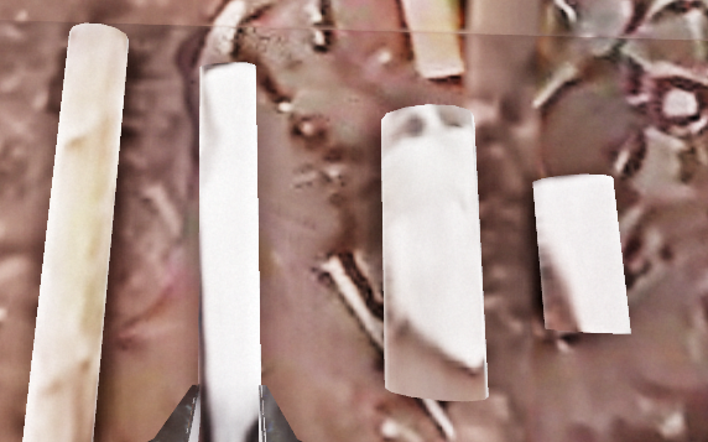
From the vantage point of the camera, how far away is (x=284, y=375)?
0.563ft

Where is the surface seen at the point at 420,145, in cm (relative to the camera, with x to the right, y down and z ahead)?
(1.7, -2.2, 16.2)

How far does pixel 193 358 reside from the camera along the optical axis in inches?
6.57

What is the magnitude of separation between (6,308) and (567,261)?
0.164 metres

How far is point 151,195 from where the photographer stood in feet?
0.557

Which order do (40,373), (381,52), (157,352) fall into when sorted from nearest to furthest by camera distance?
(40,373) < (157,352) < (381,52)

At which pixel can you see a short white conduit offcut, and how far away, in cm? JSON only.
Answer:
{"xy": [425, 225], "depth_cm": 15.9}

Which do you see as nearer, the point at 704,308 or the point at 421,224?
the point at 421,224

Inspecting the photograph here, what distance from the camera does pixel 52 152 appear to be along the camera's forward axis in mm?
165

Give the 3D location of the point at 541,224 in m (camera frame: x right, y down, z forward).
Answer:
(0.053, 0.000, 0.181)

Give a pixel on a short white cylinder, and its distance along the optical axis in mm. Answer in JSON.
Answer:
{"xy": [572, 254], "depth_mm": 173}

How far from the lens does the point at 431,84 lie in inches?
7.55

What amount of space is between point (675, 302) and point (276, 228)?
0.405 feet

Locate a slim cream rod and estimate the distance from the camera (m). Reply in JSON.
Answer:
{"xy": [81, 126], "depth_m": 0.150}

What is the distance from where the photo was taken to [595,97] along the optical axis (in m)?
0.202

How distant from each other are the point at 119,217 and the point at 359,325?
0.267 ft

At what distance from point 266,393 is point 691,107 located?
16.8cm

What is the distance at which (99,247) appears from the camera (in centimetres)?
15.1

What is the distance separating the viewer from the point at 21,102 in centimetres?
16.5

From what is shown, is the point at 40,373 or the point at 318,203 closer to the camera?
the point at 40,373
